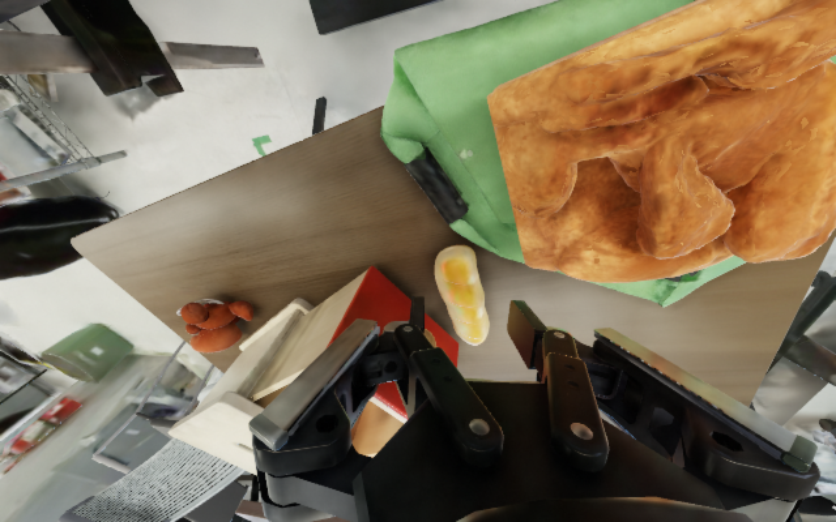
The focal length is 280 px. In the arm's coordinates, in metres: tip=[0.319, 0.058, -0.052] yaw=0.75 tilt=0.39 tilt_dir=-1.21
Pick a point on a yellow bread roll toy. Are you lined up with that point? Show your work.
Yellow bread roll toy: at (461, 259)
Where the gripper would land: (467, 271)
Offset right in the image ≈ -0.006 m
Offset up in the image ≈ 0.010 m
Image right, in the arm's axes = (cos(yaw), sin(yaw)) = (cos(0.75), sin(0.75)) = (0.732, 0.682)
Image up, in the arm's axes = (-sin(yaw), cos(yaw)) = (-0.682, 0.732)
Move = offset right * image right + offset up * image up = -0.006 * (0.732, 0.682) + 0.010 * (-0.682, 0.732) = (-0.011, 0.003) m
Goal = tip + move = (0.319, 0.058) + (-0.011, 0.003) = (0.308, 0.061) m
Length of the move = sqrt((-0.011)^2 + 0.003^2) = 0.011 m
Lined up (within 0.02 m)? 0.011 < 0.02, so yes
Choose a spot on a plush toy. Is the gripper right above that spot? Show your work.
Plush toy: at (203, 322)
Where the gripper would land: (467, 271)
Offset right in the image ≈ -0.257 m
Offset up in the image ≈ -0.102 m
Image right, in the arm's axes = (cos(yaw), sin(yaw)) = (cos(0.75), sin(0.75)) = (0.732, 0.682)
Image up, in the arm's axes = (-sin(yaw), cos(yaw)) = (-0.682, 0.732)
Move = offset right * image right + offset up * image up = -0.257 * (0.732, 0.682) + (-0.102) * (-0.682, 0.732) = (-0.119, -0.250) m
Goal = tip + move = (0.319, 0.058) + (-0.119, -0.250) = (0.200, -0.192) m
Length of the move = sqrt((-0.119)^2 + (-0.250)^2) = 0.277 m
Lined up (within 0.02 m)? 0.277 >= 0.02, so no
